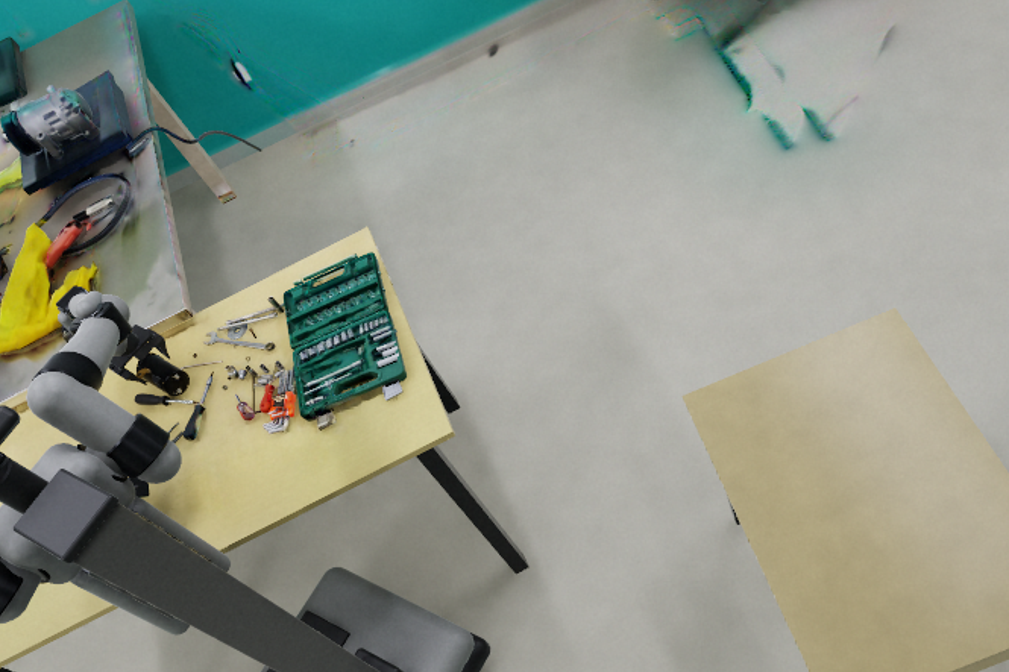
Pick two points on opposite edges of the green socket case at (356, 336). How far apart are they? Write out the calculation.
Actual span ≈ 24.3 cm
Opposite edges: (293, 353), (394, 327)
Span in the image = √((394 − 293)² + (353 − 327)²) = 104 px
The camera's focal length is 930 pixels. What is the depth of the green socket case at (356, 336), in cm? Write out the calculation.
Distance from the camera = focal length × actual span / span in the image = 930 × 24.3 / 104 = 217.3 cm
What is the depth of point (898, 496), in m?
1.72
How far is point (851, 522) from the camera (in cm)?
171.6
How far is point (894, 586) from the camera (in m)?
1.64
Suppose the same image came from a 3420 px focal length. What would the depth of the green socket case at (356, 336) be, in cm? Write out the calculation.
Distance from the camera = focal length × actual span / span in the image = 3420 × 24.3 / 104 = 799.1 cm
